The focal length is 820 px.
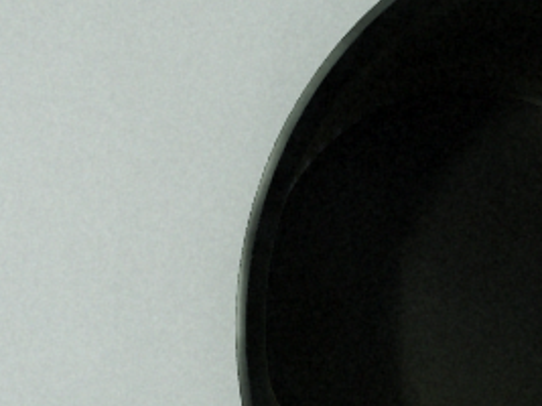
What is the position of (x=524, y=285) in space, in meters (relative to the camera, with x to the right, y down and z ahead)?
(0.084, 0.028, 0.272)

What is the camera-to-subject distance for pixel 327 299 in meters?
0.265

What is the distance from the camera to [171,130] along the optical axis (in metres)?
0.268

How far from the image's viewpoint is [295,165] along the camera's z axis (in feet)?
0.540

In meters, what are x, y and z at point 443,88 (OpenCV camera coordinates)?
(0.055, -0.036, 0.269)

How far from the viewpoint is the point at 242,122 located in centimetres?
27.1

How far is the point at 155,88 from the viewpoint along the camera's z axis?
26.9 centimetres

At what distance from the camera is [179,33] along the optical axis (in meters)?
0.271

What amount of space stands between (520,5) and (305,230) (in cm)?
9.7

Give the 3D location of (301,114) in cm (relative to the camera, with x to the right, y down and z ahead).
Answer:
(0.6, -1.6, 15.9)

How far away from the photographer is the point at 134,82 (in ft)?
0.881

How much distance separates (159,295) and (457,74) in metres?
0.115

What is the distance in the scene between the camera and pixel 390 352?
265 mm

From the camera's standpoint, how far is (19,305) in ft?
0.848
